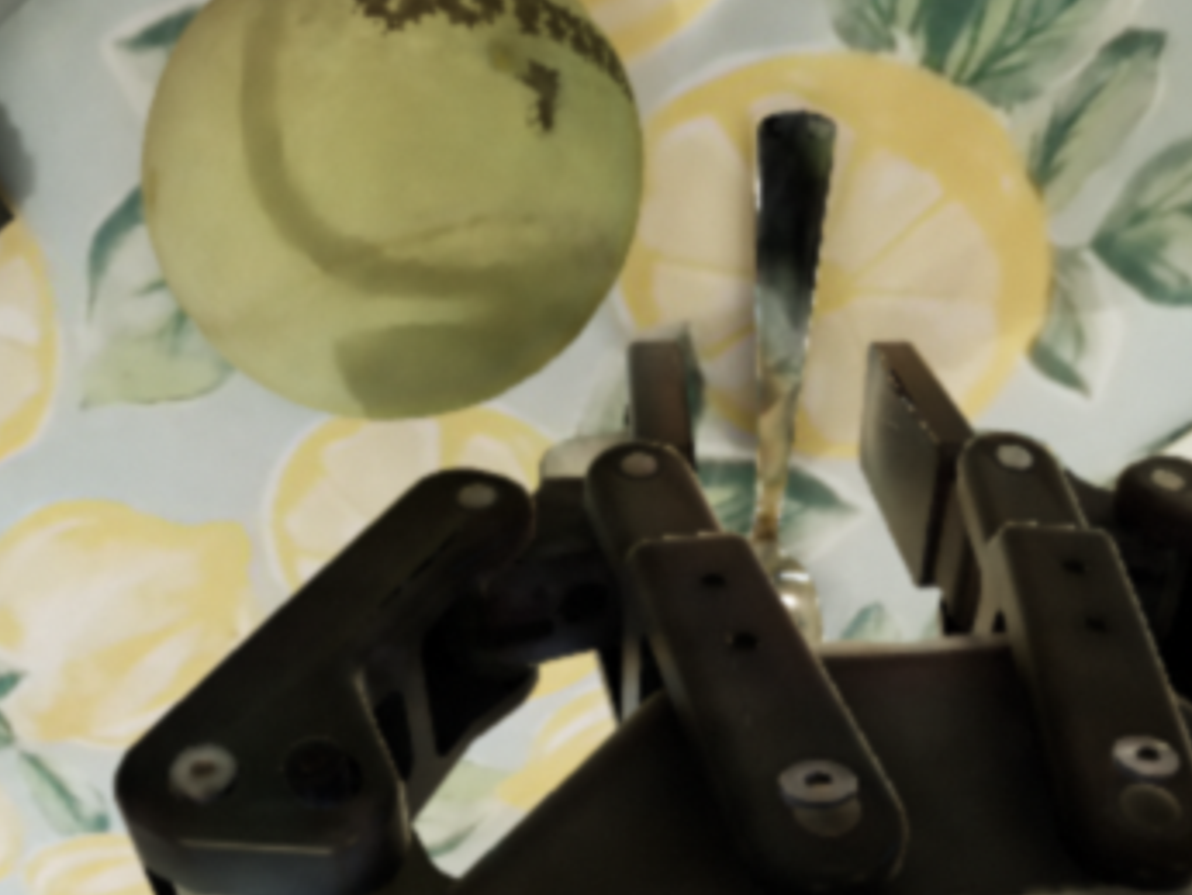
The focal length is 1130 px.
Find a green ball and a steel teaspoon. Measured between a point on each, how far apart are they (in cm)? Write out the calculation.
Green ball: pixel (385, 253), depth: about 11.8 cm
Steel teaspoon: pixel (796, 243), depth: about 18.6 cm
Difference across the image: about 5.6 cm
Depth difference = 18.6 - 11.8 = 6.8 cm
Total distance = sqrt(difference across the image^2 + depth difference^2) = sqrt(5.6^2 + 6.8^2) = 8.8 cm
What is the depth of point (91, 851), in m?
0.272
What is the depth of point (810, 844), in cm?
7.3
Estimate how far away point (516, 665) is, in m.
0.128
